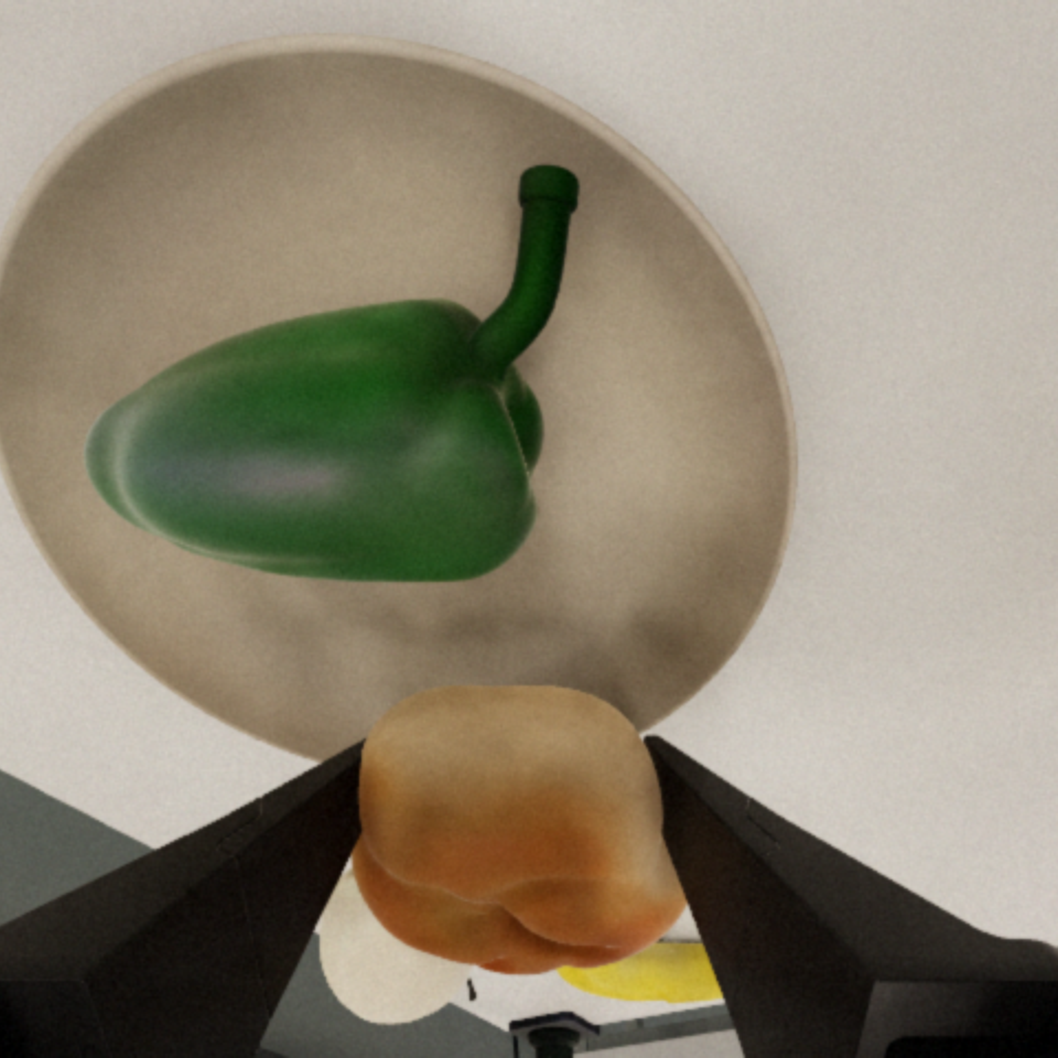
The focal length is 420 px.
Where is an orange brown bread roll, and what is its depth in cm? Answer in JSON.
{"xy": [470, 794], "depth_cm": 9.0}
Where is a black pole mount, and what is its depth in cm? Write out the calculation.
Pixel: (560, 1034)
Edge pixels: (514, 1034), (598, 1034)
Size in pixels = 598 − 514 = 84 px
Physical size ≈ 8.7 cm
Distance from the camera = focal length × physical size ÷ size in pixels = 420 × 8.7 ÷ 84 = 43.5 cm
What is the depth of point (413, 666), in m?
0.18
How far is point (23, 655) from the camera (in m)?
0.19
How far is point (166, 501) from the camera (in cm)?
6.8
